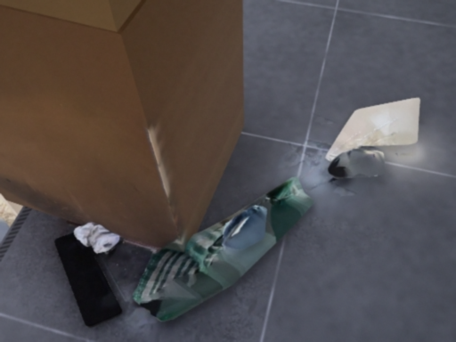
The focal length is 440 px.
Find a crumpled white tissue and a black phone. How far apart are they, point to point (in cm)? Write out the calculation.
Crumpled white tissue: pixel (102, 240), depth ≈ 62.0 cm
Black phone: pixel (103, 302), depth ≈ 58.6 cm
Offset in the image plane ≈ 7.7 cm
Depth offset = 62.0 - 58.6 = 3.4 cm
Total distance = sqrt(offset in the image plane^2 + depth offset^2) = sqrt(7.7^2 + 3.4^2) = 8.4 cm
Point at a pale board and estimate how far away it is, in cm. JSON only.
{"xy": [381, 118], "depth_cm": 73.6}
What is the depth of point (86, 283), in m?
0.60
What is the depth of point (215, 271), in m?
0.58
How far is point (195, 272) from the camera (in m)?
0.59
